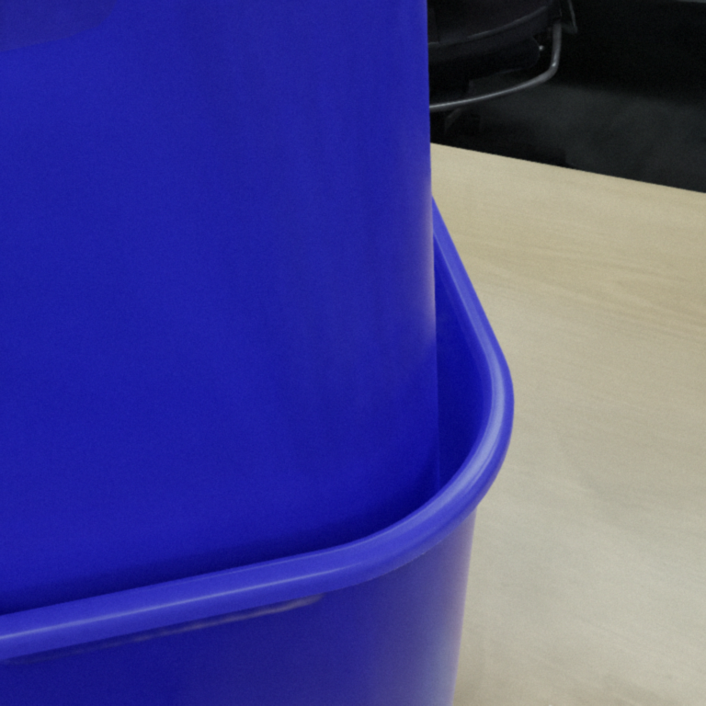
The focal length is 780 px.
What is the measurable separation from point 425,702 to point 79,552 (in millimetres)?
154

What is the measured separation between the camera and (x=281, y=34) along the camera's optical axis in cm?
11.9

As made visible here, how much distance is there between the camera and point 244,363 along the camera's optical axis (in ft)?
0.516

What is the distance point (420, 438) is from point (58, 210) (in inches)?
4.57

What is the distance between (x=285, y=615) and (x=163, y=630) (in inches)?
1.26

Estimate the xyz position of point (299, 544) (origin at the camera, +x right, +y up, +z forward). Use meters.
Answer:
(-0.014, -0.049, 0.202)

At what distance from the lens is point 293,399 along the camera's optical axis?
0.550 feet

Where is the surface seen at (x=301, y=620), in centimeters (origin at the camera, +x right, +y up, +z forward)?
(-1.3, -6.9, 20.3)

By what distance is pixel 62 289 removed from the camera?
139 mm

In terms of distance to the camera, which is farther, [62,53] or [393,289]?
[393,289]

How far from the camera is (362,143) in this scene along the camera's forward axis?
0.141 metres

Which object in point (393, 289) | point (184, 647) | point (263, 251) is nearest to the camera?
point (263, 251)

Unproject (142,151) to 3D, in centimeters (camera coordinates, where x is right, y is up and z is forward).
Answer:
(-3.3, 3.2, 12.4)

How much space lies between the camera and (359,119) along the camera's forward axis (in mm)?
138

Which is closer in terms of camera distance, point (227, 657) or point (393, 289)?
point (393, 289)

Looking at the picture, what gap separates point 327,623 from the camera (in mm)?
207

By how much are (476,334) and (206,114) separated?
124 mm

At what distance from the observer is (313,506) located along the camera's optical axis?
0.193 metres

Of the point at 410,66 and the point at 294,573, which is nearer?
the point at 410,66

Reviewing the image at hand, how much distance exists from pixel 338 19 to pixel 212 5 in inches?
0.86

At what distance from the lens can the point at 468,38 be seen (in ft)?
5.560

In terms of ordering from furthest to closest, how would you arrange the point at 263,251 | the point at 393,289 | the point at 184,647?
1. the point at 184,647
2. the point at 393,289
3. the point at 263,251
